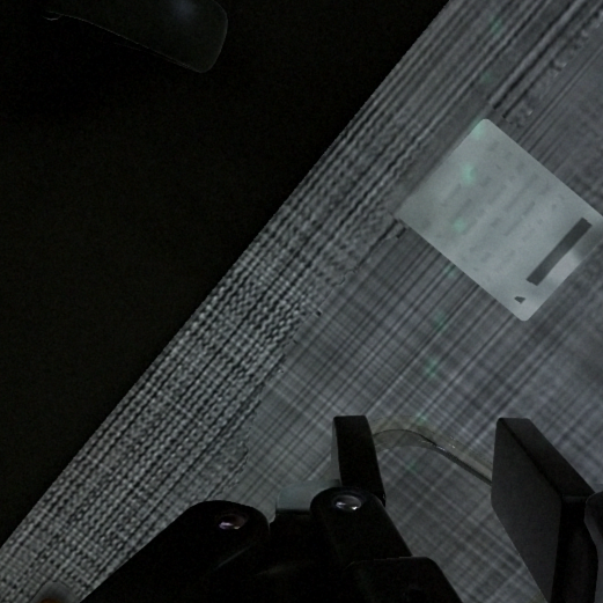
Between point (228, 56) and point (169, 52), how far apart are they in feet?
0.265

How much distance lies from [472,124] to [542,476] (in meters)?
0.148

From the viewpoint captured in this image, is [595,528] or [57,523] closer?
[595,528]

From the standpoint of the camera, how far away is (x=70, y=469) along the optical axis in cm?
27.6

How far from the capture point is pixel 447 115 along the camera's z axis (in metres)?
0.245

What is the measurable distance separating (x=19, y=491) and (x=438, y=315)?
0.581 feet

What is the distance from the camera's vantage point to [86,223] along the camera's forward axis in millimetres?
256

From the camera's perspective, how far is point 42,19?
0.163m

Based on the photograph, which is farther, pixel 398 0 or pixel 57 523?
pixel 57 523

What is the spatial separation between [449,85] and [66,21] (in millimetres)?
129

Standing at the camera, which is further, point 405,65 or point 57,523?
point 57,523

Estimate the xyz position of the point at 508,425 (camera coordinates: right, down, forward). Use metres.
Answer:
(0.043, 0.026, 0.152)

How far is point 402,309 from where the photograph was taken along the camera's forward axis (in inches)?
10.29

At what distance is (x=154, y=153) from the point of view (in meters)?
0.250

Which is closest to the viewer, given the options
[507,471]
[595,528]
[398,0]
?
[595,528]

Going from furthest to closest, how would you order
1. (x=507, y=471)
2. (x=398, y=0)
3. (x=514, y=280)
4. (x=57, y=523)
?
(x=57, y=523) > (x=514, y=280) > (x=398, y=0) > (x=507, y=471)

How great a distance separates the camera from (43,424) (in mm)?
275

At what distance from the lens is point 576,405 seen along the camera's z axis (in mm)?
271

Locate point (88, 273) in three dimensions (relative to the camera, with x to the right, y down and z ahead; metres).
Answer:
(-0.078, -0.010, 0.260)

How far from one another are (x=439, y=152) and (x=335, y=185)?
38 millimetres

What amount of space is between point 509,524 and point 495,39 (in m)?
0.163

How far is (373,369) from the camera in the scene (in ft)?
0.876

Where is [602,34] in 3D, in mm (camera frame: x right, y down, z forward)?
(100, -89, 239)
